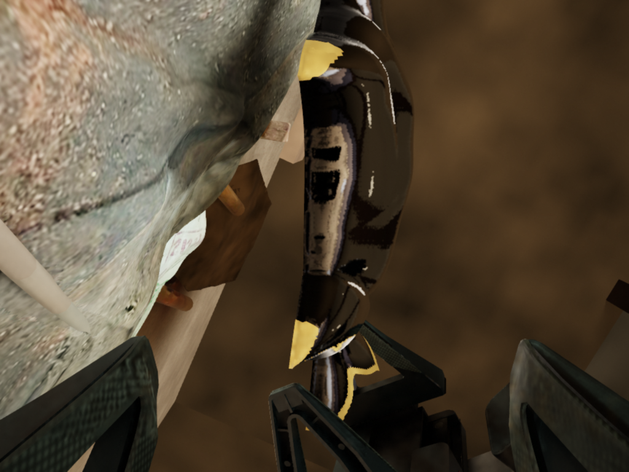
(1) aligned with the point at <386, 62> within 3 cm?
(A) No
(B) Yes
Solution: A
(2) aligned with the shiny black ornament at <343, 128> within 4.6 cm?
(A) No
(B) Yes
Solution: B
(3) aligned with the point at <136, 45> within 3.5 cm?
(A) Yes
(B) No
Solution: B
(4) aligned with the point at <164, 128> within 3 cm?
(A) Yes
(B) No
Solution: B
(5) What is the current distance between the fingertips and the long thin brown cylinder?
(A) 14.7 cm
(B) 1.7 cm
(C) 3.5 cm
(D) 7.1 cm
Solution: D
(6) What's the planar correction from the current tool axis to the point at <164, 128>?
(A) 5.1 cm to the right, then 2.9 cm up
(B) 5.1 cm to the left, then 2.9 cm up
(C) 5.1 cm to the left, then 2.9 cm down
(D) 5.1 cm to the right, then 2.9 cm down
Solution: B
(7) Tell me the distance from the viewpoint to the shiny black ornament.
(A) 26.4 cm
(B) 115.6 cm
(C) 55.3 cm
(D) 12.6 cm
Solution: D
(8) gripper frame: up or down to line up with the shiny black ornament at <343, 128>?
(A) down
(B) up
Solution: B
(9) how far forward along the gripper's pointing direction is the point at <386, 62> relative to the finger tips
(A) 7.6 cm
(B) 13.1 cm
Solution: A
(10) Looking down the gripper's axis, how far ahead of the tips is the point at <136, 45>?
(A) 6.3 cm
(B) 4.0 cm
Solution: A
